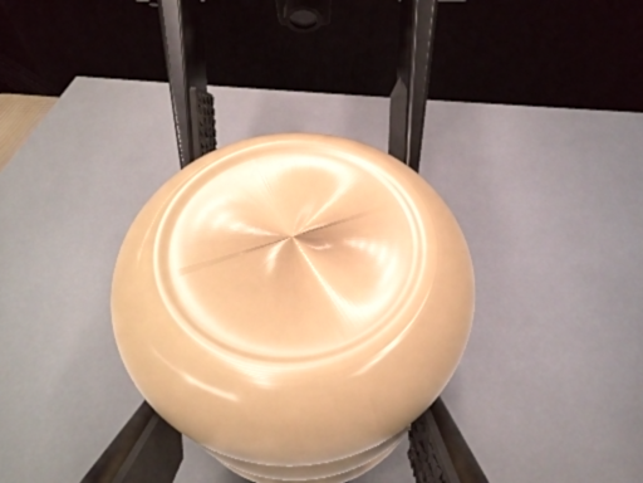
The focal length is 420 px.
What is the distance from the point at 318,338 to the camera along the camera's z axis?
97mm

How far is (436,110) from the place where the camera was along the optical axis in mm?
310

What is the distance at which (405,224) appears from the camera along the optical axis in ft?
0.378

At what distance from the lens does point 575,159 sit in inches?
10.98

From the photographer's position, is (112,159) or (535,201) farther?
(112,159)

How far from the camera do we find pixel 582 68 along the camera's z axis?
116.5 centimetres

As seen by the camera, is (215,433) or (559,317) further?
(559,317)

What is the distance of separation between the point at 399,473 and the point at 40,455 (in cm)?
14.7

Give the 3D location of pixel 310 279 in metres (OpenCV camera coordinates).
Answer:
(-0.003, 0.010, 0.105)

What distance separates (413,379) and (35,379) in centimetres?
18.2

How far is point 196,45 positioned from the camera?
15.4cm

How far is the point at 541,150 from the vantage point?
0.284 m

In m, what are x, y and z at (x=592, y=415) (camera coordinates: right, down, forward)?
(0.117, 0.075, 0.182)

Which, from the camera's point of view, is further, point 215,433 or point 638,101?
point 638,101

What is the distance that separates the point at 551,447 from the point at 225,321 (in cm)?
15.5

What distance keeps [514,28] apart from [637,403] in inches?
44.62

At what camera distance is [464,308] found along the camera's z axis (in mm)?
107
